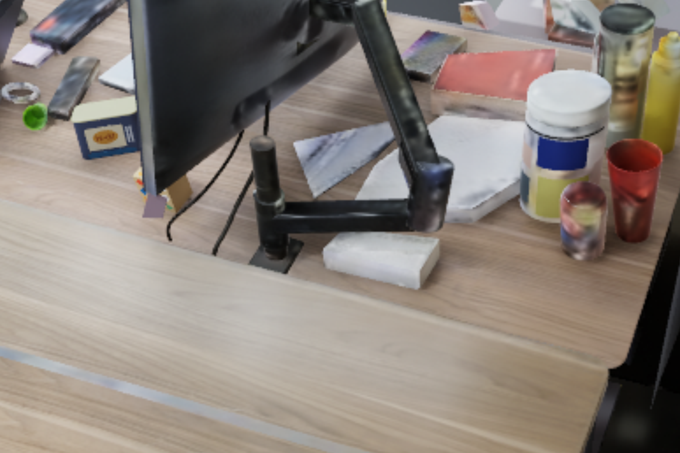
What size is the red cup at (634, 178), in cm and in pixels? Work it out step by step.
Real size ≈ 15.5 cm
Edge pixels: (634, 138), (634, 243)
Apparent size = 243 - 138 = 105 px
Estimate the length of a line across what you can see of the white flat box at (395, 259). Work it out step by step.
Real size ≈ 16.3 cm
Edge pixels: (323, 252), (435, 264)
Apparent size = sqrt((435 - 323)^2 + (264 - 252)^2) = 113 px
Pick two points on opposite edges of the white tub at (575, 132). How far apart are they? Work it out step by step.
Real size ≈ 11.8 cm
Edge pixels: (524, 142), (604, 150)
Apparent size = sqrt((604 - 524)^2 + (150 - 142)^2) = 80 px
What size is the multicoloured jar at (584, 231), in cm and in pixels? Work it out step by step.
Real size ≈ 11.8 cm
Edge pixels: (584, 180), (584, 261)
Apparent size = 261 - 180 = 81 px
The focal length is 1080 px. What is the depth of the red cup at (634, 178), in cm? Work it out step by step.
Distance = focal length * real size / apparent size = 1080 * 15.5 / 105 = 159.4 cm
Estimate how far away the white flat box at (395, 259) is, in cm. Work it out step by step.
Distance = focal length * real size / apparent size = 1080 * 16.3 / 113 = 155.8 cm
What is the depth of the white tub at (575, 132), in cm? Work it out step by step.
Distance = focal length * real size / apparent size = 1080 * 11.8 / 80 = 159.3 cm
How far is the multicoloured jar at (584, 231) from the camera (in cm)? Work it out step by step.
Distance = focal length * real size / apparent size = 1080 * 11.8 / 81 = 157.3 cm
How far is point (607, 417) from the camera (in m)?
2.41
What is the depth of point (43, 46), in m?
2.02
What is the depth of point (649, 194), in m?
1.54
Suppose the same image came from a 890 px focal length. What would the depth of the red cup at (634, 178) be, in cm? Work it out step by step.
Distance = focal length * real size / apparent size = 890 * 15.5 / 105 = 131.4 cm
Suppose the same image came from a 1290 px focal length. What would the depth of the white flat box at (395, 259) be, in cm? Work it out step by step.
Distance = focal length * real size / apparent size = 1290 * 16.3 / 113 = 186.1 cm
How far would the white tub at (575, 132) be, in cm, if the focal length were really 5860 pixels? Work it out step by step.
Distance = focal length * real size / apparent size = 5860 * 11.8 / 80 = 864.4 cm
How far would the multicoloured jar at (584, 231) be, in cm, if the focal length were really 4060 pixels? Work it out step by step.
Distance = focal length * real size / apparent size = 4060 * 11.8 / 81 = 591.5 cm
